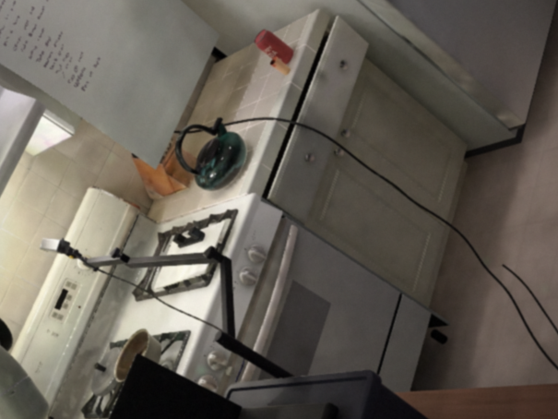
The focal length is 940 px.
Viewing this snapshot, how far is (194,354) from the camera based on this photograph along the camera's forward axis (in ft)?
8.418

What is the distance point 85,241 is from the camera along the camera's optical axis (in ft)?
9.947

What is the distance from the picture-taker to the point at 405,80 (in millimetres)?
3353

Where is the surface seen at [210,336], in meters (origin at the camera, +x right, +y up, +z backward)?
(-0.189, -0.351, -2.604)

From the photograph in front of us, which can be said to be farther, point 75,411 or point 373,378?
point 75,411

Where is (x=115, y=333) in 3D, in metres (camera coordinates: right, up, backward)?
(-0.527, -0.401, -3.037)

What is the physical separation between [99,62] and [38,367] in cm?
95.2

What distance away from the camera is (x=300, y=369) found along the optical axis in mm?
2749

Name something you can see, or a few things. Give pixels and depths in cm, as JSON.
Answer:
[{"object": "kettle", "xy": [226, 158], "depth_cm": 288.2}, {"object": "burner grate", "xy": [214, 219], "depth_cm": 287.9}]

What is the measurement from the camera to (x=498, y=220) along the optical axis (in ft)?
10.956

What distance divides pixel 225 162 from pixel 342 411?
1304 mm

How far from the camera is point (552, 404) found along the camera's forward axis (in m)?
1.610

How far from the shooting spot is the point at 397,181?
128.07 inches

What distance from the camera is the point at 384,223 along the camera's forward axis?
10.428 feet

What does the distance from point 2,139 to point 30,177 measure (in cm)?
49.1

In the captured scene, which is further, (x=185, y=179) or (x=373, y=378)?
(x=185, y=179)

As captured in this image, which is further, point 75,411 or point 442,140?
point 442,140

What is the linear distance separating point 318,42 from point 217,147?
20.26 inches
